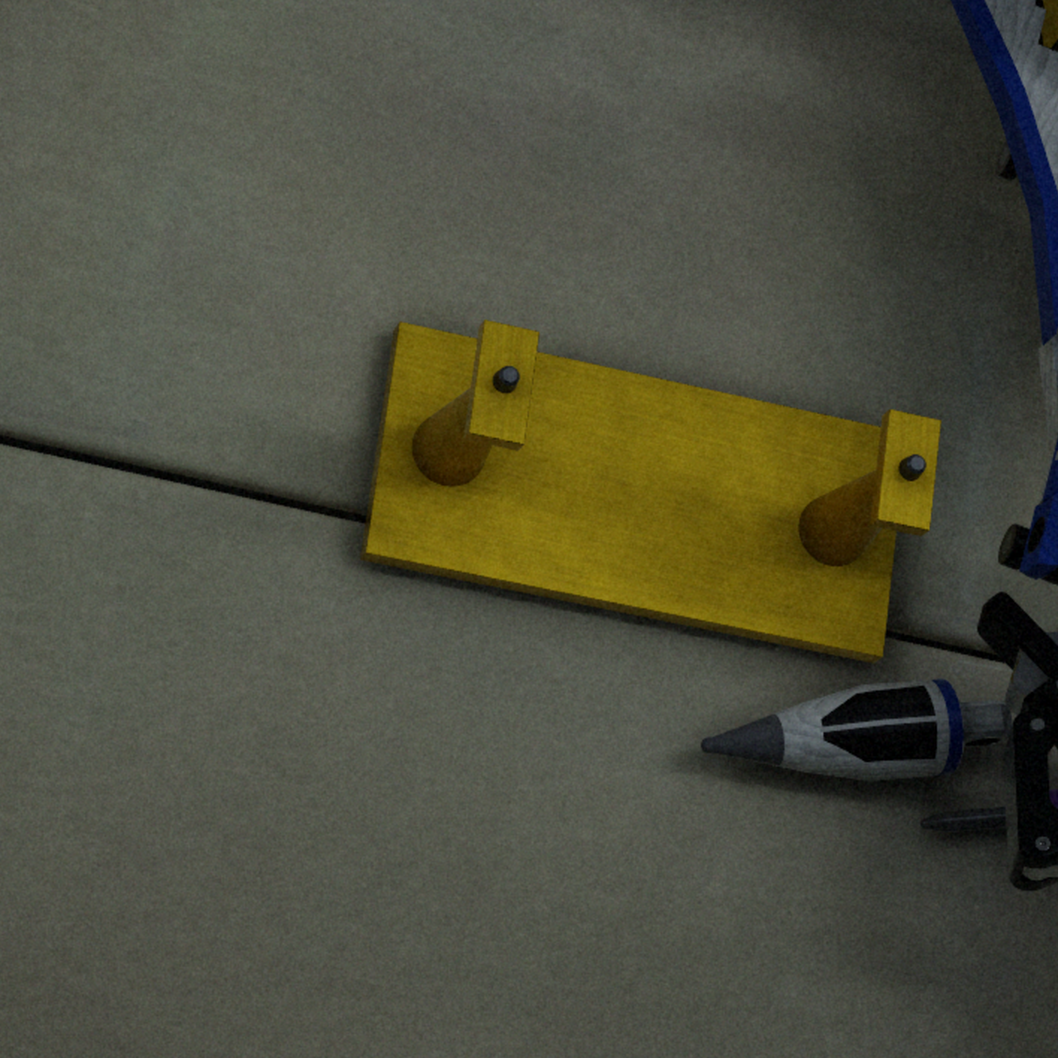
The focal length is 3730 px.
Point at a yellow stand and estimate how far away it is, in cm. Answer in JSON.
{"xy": [579, 440], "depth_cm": 138.4}
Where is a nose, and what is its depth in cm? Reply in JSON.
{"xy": [843, 722], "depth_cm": 137.0}
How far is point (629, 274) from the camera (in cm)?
141.9
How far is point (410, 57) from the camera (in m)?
1.410
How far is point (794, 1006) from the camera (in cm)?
137.6
